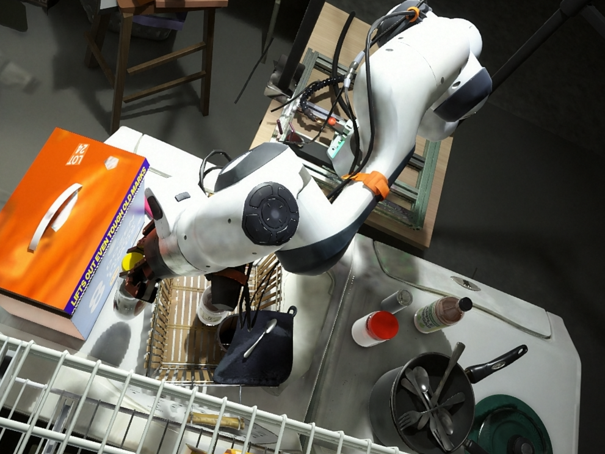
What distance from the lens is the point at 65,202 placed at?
0.818 m

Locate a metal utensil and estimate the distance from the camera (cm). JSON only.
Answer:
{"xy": [455, 355], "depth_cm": 106.1}

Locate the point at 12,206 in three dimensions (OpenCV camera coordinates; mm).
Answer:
(-468, -33, 805)

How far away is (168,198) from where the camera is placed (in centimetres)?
60.6

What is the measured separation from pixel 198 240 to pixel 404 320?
809 mm

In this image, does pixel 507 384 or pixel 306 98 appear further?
pixel 306 98

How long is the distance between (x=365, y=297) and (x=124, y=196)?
644 mm

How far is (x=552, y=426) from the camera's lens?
125.0cm

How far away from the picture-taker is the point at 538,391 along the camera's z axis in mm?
1276

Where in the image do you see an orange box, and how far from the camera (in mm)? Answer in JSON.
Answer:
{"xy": [50, 212], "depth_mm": 776}

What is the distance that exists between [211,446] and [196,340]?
714 millimetres

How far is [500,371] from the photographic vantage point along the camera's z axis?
1.268m

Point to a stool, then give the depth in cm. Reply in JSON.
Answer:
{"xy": [92, 54], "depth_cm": 216.4}

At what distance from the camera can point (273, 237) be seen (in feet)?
1.701

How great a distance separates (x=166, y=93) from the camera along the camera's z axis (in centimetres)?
234.4

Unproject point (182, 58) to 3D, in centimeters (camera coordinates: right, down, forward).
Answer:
(-58.9, -82.6, 244.2)

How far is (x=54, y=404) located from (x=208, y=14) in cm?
142.5

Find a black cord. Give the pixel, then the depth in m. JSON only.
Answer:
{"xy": [348, 20], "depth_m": 1.683}

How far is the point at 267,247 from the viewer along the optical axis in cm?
52.0

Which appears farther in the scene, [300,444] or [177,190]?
[300,444]

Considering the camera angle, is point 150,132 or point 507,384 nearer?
point 507,384

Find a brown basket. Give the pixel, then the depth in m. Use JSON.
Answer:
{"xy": [162, 340], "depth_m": 1.044}
